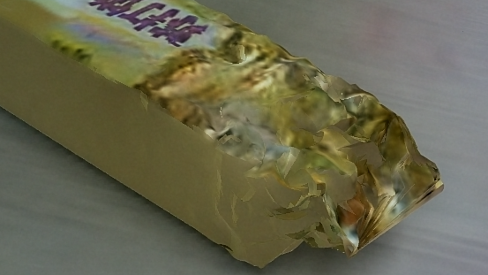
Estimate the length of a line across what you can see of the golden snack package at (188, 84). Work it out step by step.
Real span: about 7.1 cm
Edge pixels: (132, 189), (226, 15)
Span in the image = sqrt((226 - 132)^2 + (189 - 15)^2) = 198 px
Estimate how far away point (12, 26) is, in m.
0.257
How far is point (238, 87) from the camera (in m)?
0.244
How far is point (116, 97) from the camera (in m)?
0.242
